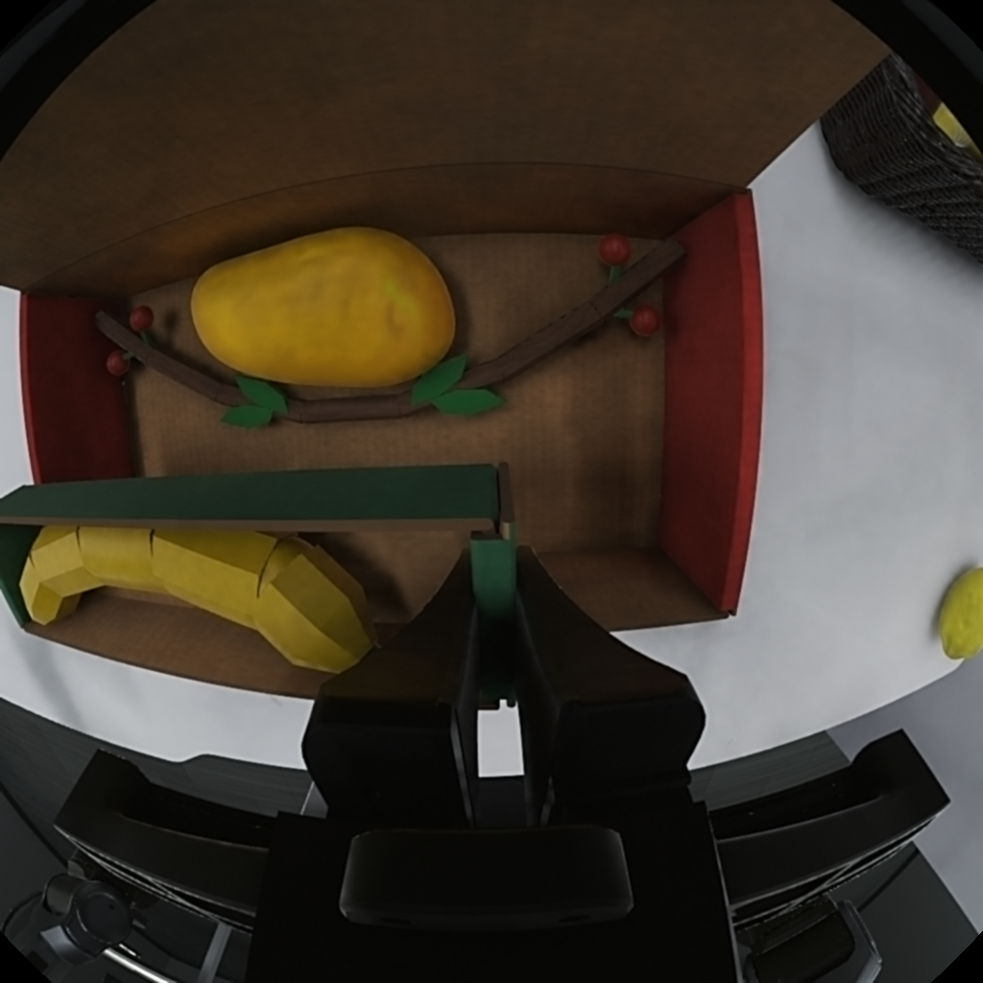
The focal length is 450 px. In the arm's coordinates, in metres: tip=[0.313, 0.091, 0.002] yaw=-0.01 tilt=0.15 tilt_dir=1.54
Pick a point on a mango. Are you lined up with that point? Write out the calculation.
Mango: pixel (321, 279)
Going straight down, the gripper lands at: (495, 568)
Offset right in the picture ≈ -0.056 m
Offset up in the picture ≈ 0.089 m
Picture right, in the arm's axes = (cos(yaw), sin(yaw)) = (cos(-0.01), sin(-0.01)) = (1.000, -0.010)
Picture up, in the arm's axes = (-sin(yaw), cos(yaw)) = (0.010, 1.000)
Move = offset right × picture right + offset up × picture up = -0.056 × (1.000, -0.010) + 0.089 × (0.010, 1.000) = (-0.055, 0.090) m
Goal = tip + move = (0.313, 0.091) + (-0.055, 0.090) = (0.258, 0.181) m
Length of the move = √((-0.055)² + 0.090²) = 0.105 m
Lined up (within 0.02 m)? 0.105 ≥ 0.02, so no
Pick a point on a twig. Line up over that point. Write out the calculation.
Twig: pixel (426, 392)
Going straight down, the gripper lands at: (495, 568)
Offset right in the picture ≈ -0.026 m
Offset up in the picture ≈ 0.046 m
Picture right, in the arm's axes = (cos(yaw), sin(yaw)) = (cos(-0.01), sin(-0.01)) = (1.000, -0.010)
Picture up, in the arm's axes = (-sin(yaw), cos(yaw)) = (0.010, 1.000)
Move = offset right × picture right + offset up × picture up = -0.026 × (1.000, -0.010) + 0.046 × (0.010, 1.000) = (-0.026, 0.046) m
Goal = tip + move = (0.313, 0.091) + (-0.026, 0.046) = (0.287, 0.137) m
Length of the move = √((-0.026)² + 0.046²) = 0.053 m
Already lined up (within 0.02 m)? 0.053 ≥ 0.02, so no
